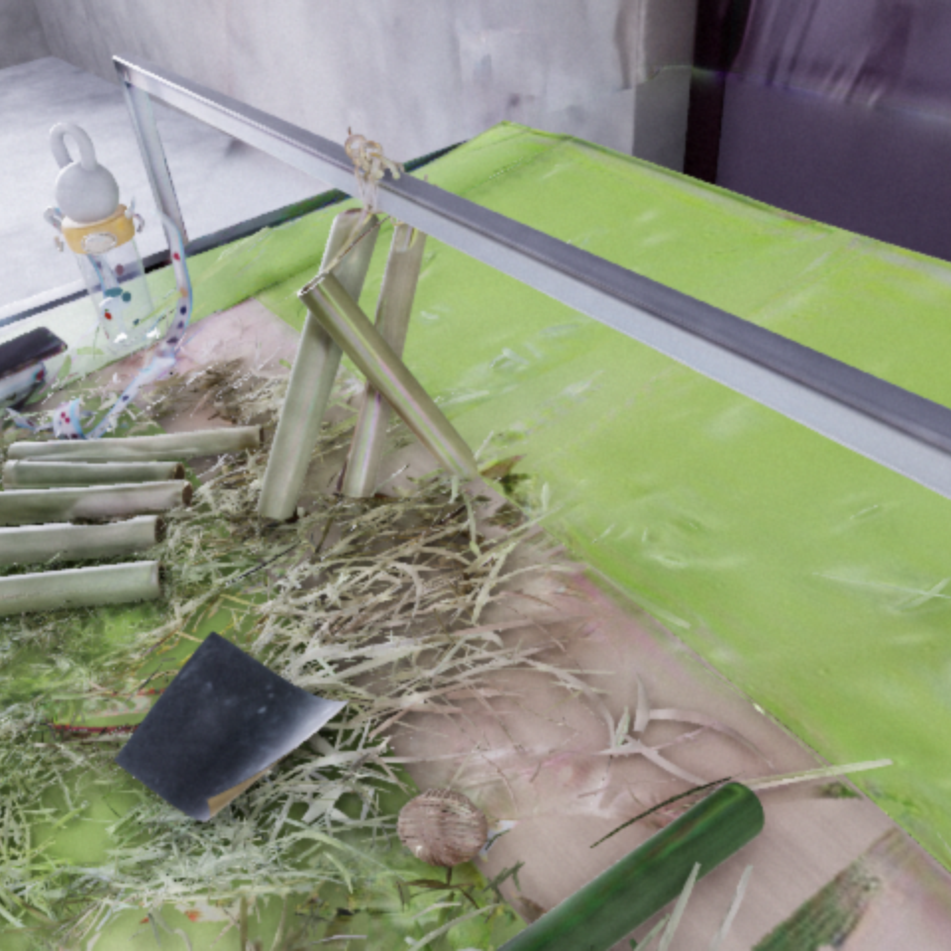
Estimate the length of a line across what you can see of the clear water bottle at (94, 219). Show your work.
Real size ≈ 26.3 cm
Endpoints: (49, 131), (156, 338)
Apparent size = √((156 − 49)² + (338 − 131)²) = 233 px
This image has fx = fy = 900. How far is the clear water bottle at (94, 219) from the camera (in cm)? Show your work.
Distance = focal length × real size / apparent size = 900 × 26.3 / 233 = 101.6 cm
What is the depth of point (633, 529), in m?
0.77
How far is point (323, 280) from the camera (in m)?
0.74
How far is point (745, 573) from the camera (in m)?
0.71
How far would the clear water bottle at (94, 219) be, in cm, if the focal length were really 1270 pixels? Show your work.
Distance = focal length × real size / apparent size = 1270 × 26.3 / 233 = 143.4 cm
